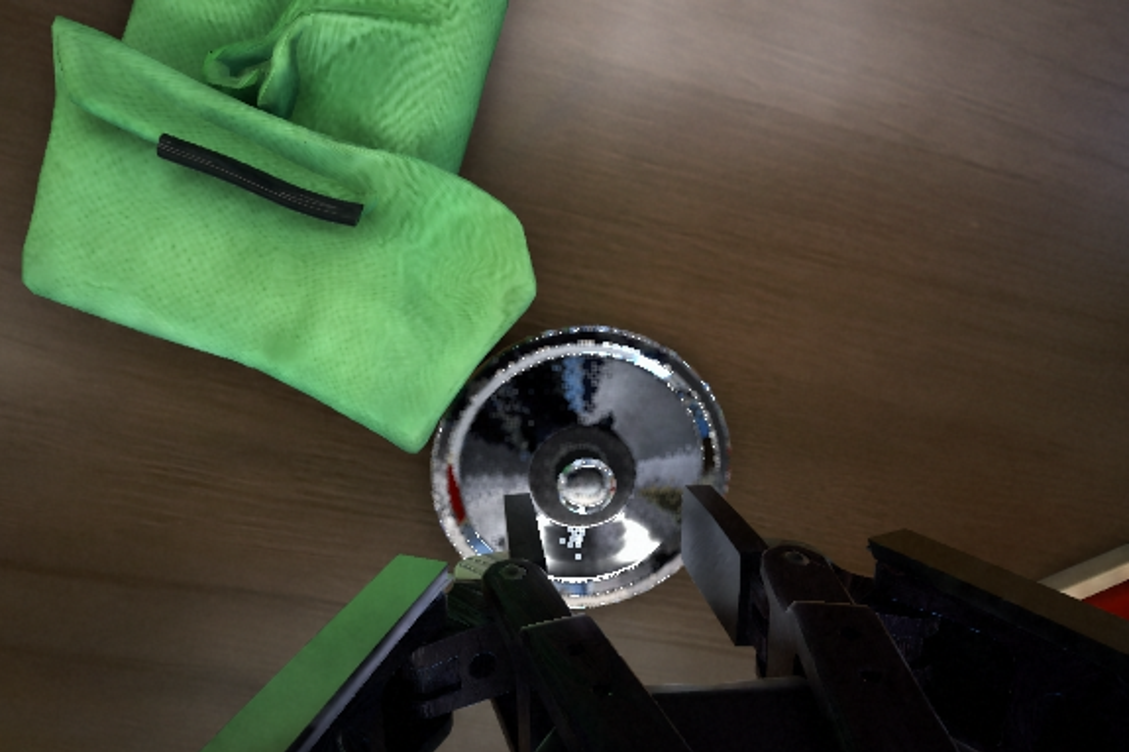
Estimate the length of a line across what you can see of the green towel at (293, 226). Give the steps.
Real span ≈ 12.4 cm
Endpoints: (29, 226), (522, 226)
Apparent span = 522 − 29 = 493 px
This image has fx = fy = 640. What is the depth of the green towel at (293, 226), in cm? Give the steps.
Distance from the camera = focal length × real span ÷ apparent span = 640 × 12.4 ÷ 493 = 16.1 cm
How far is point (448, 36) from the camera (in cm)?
16.1
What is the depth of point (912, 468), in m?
0.218
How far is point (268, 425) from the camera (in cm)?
20.5
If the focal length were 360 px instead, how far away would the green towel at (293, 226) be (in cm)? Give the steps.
Distance from the camera = focal length × real span ÷ apparent span = 360 × 12.4 ÷ 493 = 9.1 cm
